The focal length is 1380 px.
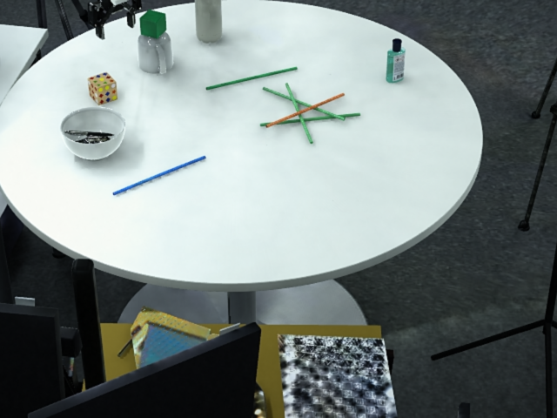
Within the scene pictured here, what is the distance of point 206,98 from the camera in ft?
11.381

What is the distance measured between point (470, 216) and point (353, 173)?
113.2cm

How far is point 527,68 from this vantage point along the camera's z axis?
4914 millimetres

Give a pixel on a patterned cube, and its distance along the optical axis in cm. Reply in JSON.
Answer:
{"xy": [100, 90], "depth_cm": 342.2}

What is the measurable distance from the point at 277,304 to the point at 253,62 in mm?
740

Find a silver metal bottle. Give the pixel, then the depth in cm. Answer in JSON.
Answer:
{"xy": [209, 31], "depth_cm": 364.5}

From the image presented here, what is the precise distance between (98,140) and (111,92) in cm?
22.1

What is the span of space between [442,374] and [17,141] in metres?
1.301

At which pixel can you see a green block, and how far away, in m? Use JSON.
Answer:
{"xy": [154, 28], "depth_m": 3.493}

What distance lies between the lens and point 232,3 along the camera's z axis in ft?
12.609

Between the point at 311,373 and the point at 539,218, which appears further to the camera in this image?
the point at 539,218

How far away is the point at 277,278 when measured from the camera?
115.47 inches

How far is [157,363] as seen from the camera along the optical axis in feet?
6.641

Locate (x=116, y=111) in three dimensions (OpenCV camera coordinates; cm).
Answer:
(-38.7, -23.1, 328.3)

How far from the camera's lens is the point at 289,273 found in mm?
2944

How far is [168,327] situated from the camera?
9.167 ft

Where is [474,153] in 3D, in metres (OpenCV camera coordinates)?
(0.467, -0.131, 3.282)

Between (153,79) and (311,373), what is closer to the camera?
(311,373)

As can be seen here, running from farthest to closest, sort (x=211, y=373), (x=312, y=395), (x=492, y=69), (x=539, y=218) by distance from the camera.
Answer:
(x=492, y=69) > (x=539, y=218) > (x=312, y=395) > (x=211, y=373)

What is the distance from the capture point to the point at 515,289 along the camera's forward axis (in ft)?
13.136

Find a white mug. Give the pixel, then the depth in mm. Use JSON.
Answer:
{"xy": [148, 55], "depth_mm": 3528}
